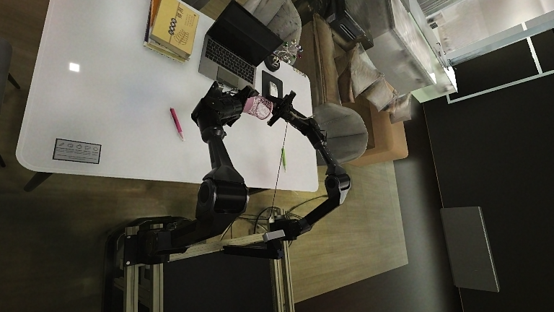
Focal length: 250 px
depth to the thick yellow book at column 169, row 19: 91cm
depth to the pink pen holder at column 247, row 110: 87cm
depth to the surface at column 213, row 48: 109cm
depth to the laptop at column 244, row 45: 115cm
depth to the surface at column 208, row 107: 63cm
